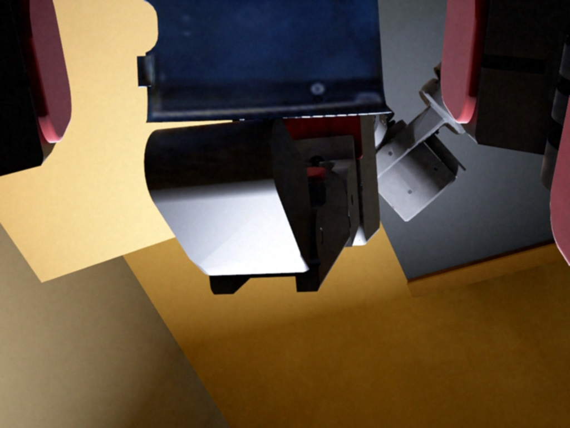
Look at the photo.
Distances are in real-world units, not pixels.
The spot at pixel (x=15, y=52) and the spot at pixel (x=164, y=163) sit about 5.6 centimeters from each other.
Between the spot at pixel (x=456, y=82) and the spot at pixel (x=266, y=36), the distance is 6.1 centimeters.
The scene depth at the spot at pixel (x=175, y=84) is 17.4 centimeters.
